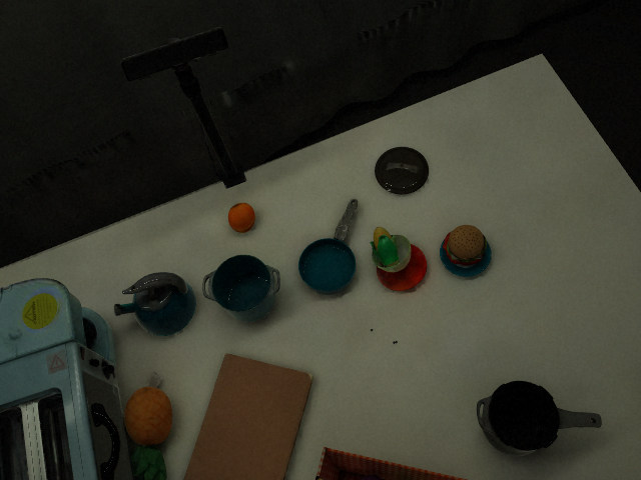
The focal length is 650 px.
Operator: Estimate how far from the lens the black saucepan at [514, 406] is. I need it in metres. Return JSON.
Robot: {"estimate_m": 1.14}
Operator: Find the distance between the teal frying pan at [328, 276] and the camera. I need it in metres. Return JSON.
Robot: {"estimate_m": 1.29}
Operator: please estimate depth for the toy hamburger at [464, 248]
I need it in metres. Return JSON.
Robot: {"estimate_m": 1.21}
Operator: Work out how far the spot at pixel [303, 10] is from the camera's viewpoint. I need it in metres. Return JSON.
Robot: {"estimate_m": 1.77}
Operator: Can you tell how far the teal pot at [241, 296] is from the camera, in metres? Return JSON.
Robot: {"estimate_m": 1.29}
